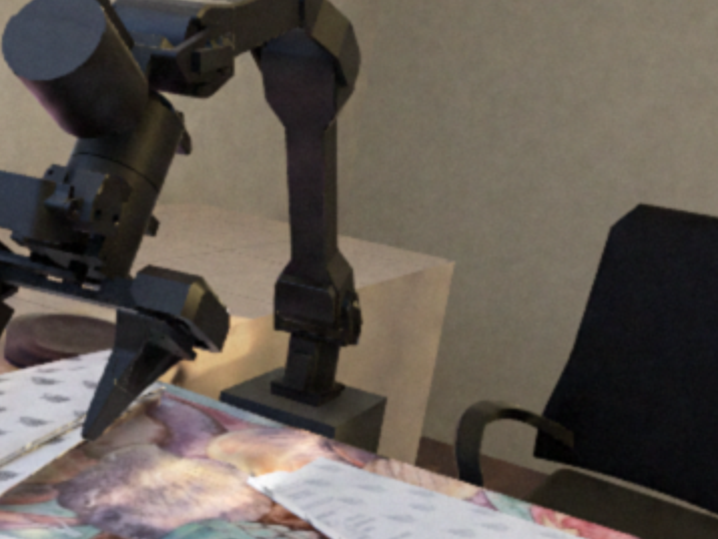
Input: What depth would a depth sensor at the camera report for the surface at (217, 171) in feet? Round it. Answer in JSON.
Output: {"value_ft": 8}
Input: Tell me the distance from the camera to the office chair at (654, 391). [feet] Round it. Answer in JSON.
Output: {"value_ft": 6}
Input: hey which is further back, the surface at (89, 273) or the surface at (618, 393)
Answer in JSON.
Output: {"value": "surface at (618, 393)"}
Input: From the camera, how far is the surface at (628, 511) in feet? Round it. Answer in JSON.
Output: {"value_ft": 5}
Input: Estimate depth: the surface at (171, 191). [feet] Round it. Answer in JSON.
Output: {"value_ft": 7}
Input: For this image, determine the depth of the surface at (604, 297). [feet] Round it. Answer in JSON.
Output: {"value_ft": 6}
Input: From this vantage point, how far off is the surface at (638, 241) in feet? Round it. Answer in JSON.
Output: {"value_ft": 6}
